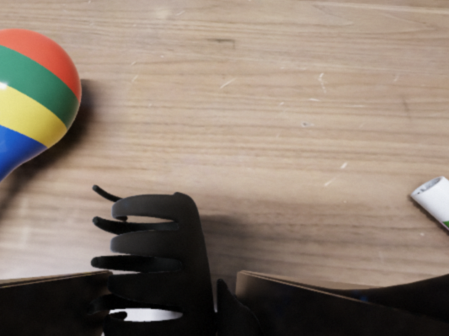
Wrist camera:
Query: Is the colourful maraca at (2, 106) located on the left relative to the gripper in this image? Write 1 for yes and 0 for no.
Result: 1
Query: Gripper frame: the colourful maraca at (2, 106)'s up/down offset from the tool axis? Tell me briefly.
Result: Target offset 6.0 cm up.
Query: Depth to the colourful maraca at (2, 106), please. Tell me briefly.
Result: Roughly 11.1 cm.
